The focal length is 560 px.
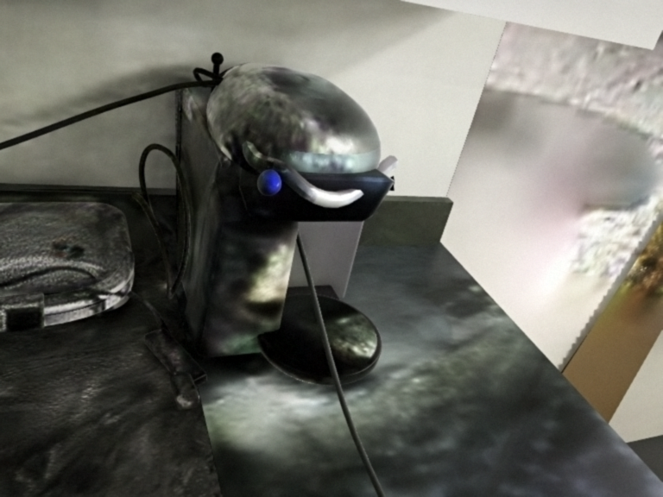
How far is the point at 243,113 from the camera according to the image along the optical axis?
632 millimetres

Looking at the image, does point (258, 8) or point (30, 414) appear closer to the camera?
point (30, 414)

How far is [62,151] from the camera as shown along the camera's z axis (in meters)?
0.79

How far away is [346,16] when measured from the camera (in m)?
0.82

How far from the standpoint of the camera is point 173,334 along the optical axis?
73.3 centimetres

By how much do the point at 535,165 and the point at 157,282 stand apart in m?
0.76

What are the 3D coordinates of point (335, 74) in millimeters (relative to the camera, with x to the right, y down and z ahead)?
(6, -269, 866)

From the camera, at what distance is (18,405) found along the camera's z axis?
0.59 meters

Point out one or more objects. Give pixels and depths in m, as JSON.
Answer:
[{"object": "coffee machine", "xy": [249, 254], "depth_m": 0.642}]

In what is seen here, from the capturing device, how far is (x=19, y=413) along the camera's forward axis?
0.58 metres

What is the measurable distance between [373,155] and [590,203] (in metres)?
0.79

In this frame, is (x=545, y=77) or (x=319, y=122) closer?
(x=319, y=122)

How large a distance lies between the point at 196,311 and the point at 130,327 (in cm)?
10.1

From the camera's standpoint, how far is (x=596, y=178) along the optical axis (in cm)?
120.0

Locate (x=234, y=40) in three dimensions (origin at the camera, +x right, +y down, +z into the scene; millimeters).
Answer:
(-136, -293, 786)

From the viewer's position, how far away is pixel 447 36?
89.9 cm

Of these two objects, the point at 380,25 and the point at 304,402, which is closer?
the point at 304,402

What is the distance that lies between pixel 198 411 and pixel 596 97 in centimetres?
92.6
